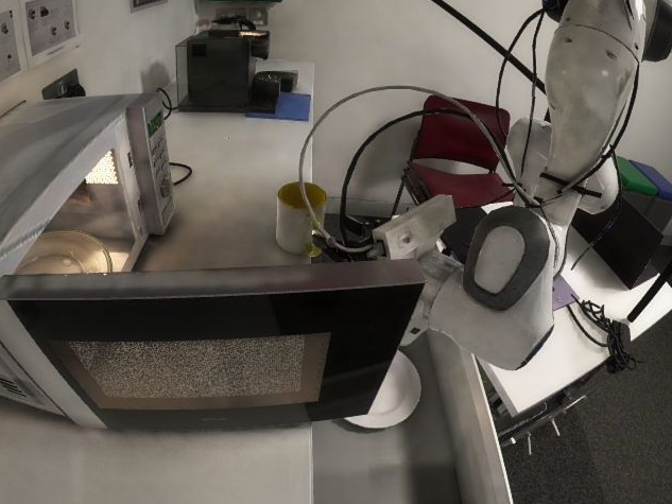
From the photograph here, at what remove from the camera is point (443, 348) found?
2.287ft

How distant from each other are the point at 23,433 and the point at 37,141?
15.04 inches

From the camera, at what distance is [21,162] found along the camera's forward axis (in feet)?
1.08

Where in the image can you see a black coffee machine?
(217, 69)

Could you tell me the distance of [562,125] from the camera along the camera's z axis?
1.239 ft

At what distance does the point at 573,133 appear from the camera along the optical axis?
0.37 meters

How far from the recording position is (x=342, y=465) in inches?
22.15

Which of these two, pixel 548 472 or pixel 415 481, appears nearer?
pixel 415 481

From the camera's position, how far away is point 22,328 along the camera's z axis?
224 mm

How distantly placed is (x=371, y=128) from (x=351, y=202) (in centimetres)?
47.7

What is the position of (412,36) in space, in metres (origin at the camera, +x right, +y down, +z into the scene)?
(0.369, -1.032, 1.578)

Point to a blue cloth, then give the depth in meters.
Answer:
(292, 107), 1.145 meters

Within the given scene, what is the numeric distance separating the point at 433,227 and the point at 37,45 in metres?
0.79

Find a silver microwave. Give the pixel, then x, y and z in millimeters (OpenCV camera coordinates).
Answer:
(228,366), at (-90, 97, 299)

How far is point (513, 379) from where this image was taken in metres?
0.67

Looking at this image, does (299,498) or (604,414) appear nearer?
(299,498)

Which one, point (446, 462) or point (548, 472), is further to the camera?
point (548, 472)

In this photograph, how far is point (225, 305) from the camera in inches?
9.70

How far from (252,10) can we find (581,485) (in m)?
2.53

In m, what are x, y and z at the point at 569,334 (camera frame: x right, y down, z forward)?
(0.558, 0.200, 0.768)
